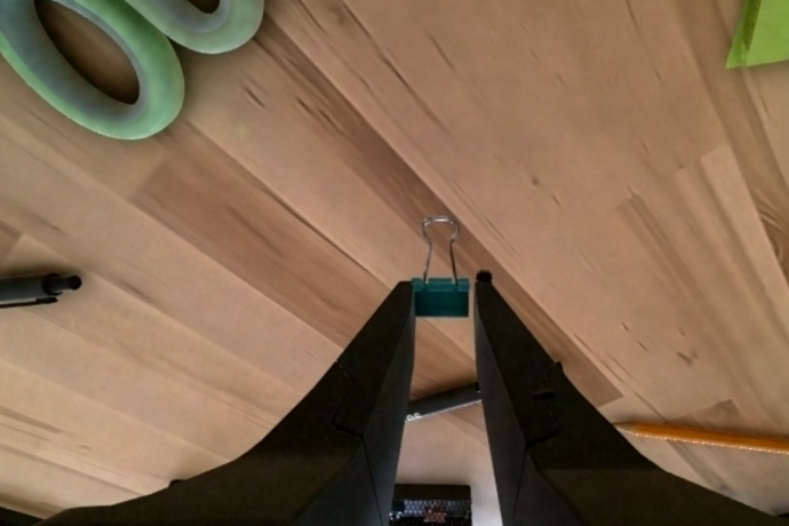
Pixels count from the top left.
(1) Fingertip proximity: the black pen at 33,288 or the orange pencil at 709,437?
Solution: the black pen
